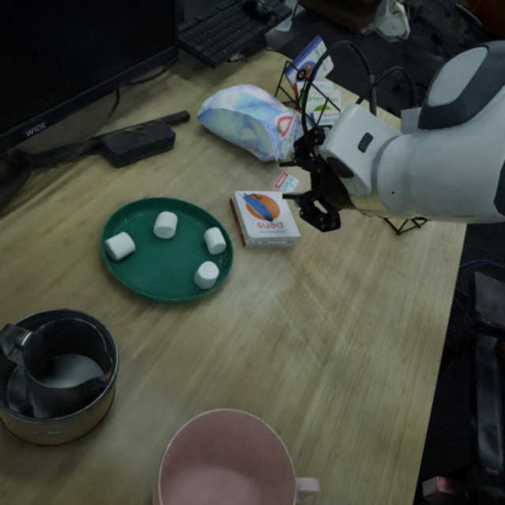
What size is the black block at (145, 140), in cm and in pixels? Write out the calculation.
Actual size ≈ 13.0 cm
Edges: (101, 155), (173, 131)
Size in the image = √((173 - 101)² + (155 - 131)²) = 76 px
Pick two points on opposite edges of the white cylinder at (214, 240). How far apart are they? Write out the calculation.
Actual size ≈ 3.9 cm
Edges: (210, 228), (219, 253)
Size in the image = √((219 - 210)² + (253 - 228)²) = 27 px
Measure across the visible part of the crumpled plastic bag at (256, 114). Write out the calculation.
Actual size ≈ 10.9 cm
Edges: (238, 145), (269, 93)
Size in the image = √((269 - 238)² + (145 - 93)²) = 61 px
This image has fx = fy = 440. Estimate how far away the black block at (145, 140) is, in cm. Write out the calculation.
Distance from the camera = focal length × actual size / size in the image = 440 × 13.0 / 76 = 75.3 cm
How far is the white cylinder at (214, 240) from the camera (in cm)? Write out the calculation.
Distance from the camera = focal length × actual size / size in the image = 440 × 3.9 / 27 = 63.6 cm
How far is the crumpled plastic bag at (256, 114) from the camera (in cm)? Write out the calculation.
Distance from the camera = focal length × actual size / size in the image = 440 × 10.9 / 61 = 78.6 cm
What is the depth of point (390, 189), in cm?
43.8
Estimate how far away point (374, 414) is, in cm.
57.7
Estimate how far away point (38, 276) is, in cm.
56.1
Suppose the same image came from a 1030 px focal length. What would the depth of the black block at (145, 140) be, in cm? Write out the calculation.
Distance from the camera = focal length × actual size / size in the image = 1030 × 13.0 / 76 = 176.2 cm
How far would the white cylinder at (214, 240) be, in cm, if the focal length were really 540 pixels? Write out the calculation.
Distance from the camera = focal length × actual size / size in the image = 540 × 3.9 / 27 = 78.0 cm
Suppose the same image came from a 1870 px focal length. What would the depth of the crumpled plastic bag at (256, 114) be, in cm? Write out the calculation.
Distance from the camera = focal length × actual size / size in the image = 1870 × 10.9 / 61 = 334.1 cm
